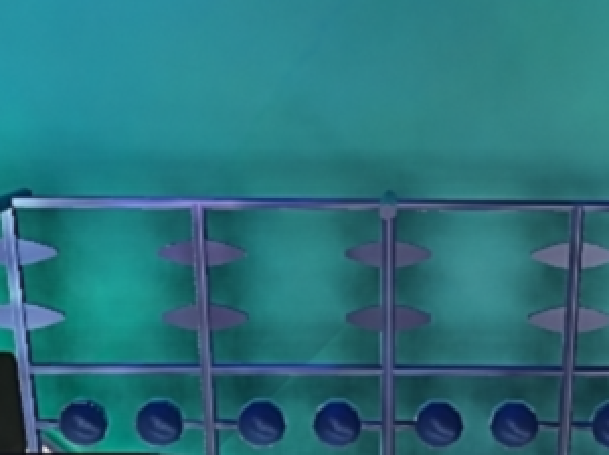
- the dark plastic parts runner at (83, 423) distance to camera (cm): 14.1
- the spot at (231, 322) / the dark plastic parts runner at (83, 423) distance (cm): 3.1
- the spot at (383, 233) depth estimate (cm): 12.9
- the spot at (272, 435) distance from lens (cm): 13.8
- the spot at (579, 326) distance from lens (cm): 12.9
